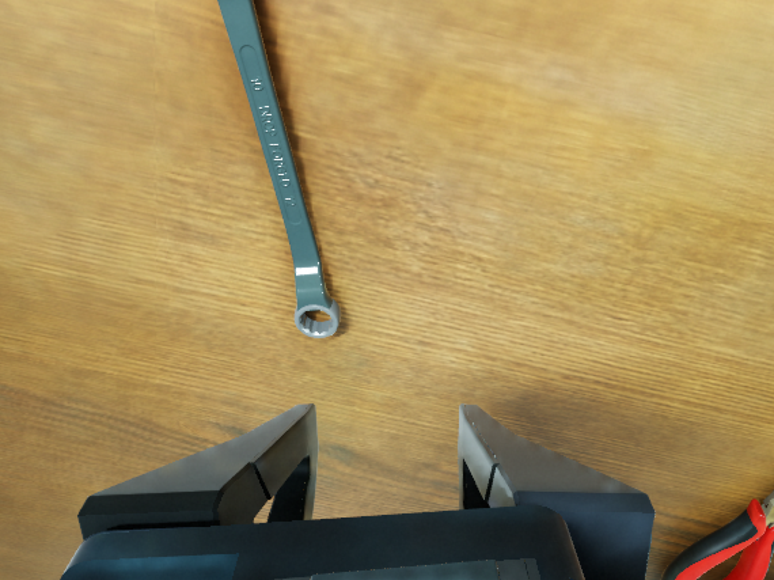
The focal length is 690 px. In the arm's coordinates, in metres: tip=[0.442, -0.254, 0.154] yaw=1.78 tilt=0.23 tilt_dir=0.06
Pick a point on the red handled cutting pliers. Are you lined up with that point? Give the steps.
Red handled cutting pliers: pixel (747, 529)
Where the gripper would land: (405, 234)
Gap right in the image ≈ 0.168 m
Gap up in the image ≈ -0.157 m
Image right, in the arm's axes = (cos(yaw), sin(yaw)) = (cos(1.78), sin(1.78)) = (-0.208, 0.978)
Image up, in the arm's axes = (-sin(yaw), cos(yaw)) = (-0.978, -0.208)
Move = gap right × image right + gap up × image up = 0.168 × (-0.208, 0.978) + (-0.157) × (-0.978, -0.208) = (0.119, 0.197) m
New position = tip + move = (0.442, -0.254) + (0.119, 0.197) = (0.561, -0.057) m
Distance to move = √(0.119² + 0.197²) = 0.230 m
Lined up (within 0.02 m)? 0.230 ≥ 0.02, so no
